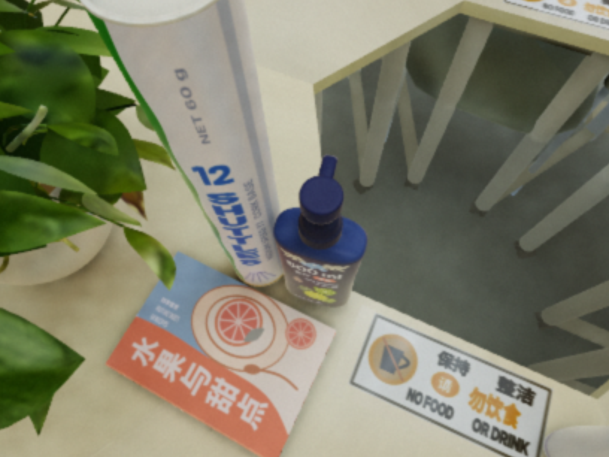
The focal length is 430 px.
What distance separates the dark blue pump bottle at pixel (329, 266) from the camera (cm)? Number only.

36.4

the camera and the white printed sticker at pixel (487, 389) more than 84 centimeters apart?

nope

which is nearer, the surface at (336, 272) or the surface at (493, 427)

surface at (336, 272)

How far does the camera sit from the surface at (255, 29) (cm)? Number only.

68.1

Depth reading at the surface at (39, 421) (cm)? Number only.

29.2

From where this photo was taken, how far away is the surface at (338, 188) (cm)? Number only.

29.6

